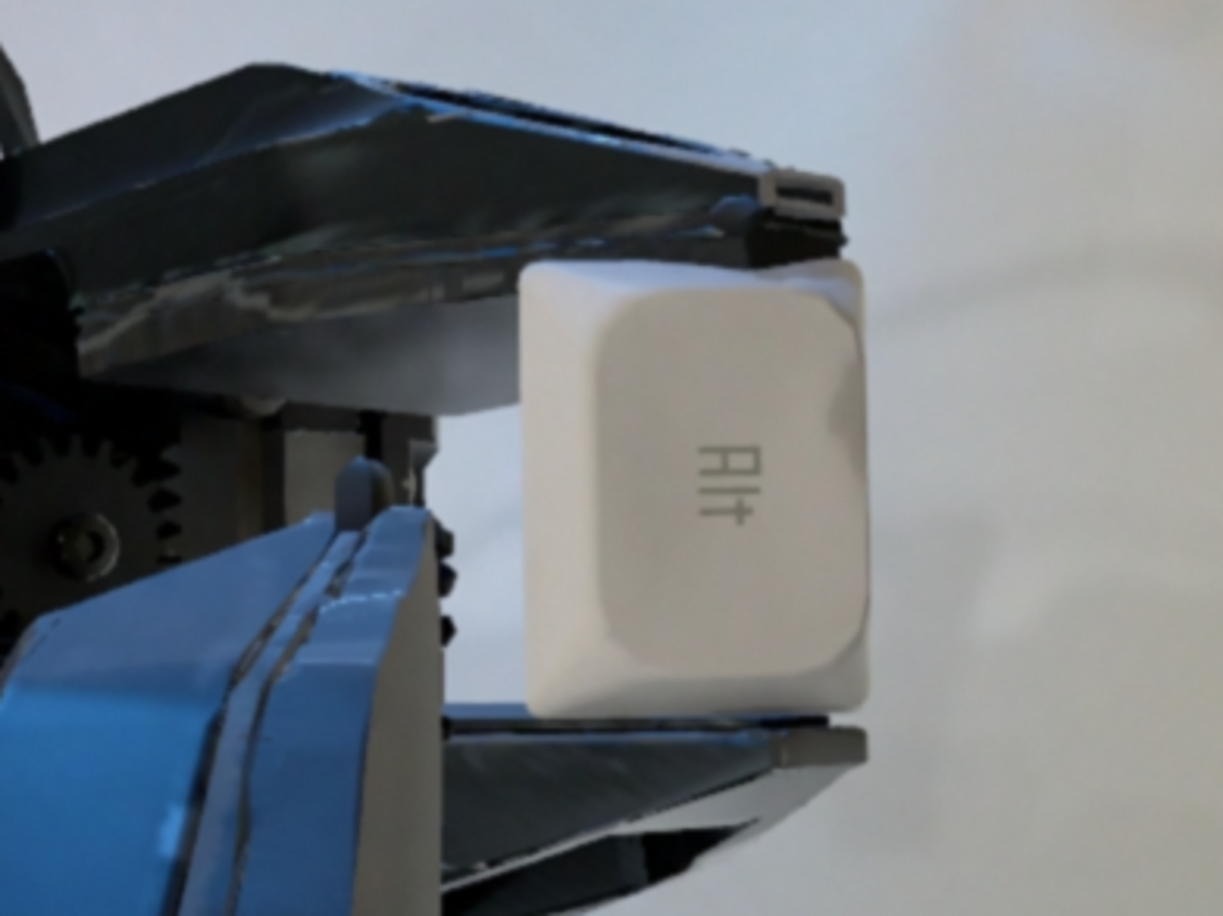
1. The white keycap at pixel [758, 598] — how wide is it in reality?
1.8 cm
